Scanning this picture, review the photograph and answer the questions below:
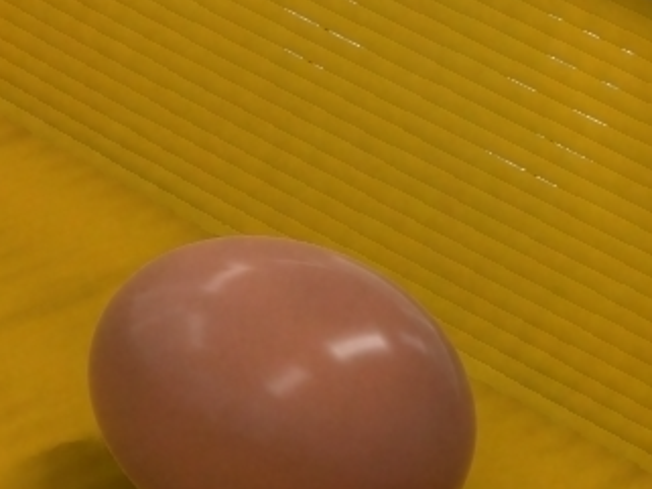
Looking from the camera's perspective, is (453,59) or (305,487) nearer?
(305,487)

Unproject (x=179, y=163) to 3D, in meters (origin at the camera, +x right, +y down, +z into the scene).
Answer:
(-0.025, -0.014, 0.550)

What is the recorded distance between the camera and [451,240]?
0.52 meters

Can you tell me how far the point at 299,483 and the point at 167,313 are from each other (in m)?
0.03

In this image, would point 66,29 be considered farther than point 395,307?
Yes

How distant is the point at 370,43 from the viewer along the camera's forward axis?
1.769ft

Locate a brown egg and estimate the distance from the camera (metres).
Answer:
(285,350), 0.429 metres

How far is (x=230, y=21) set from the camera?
1.812 feet

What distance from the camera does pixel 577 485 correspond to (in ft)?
1.61

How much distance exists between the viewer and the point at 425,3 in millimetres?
537

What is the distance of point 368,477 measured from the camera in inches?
16.87

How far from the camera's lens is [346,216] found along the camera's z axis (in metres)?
0.53

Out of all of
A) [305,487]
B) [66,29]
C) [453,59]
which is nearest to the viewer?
[305,487]

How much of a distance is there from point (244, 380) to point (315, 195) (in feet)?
0.36

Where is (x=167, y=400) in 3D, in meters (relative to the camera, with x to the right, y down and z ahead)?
(-0.021, 0.021, 0.435)

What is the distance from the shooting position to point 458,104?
0.53 m

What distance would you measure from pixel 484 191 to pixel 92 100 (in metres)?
0.08

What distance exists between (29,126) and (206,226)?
0.135ft
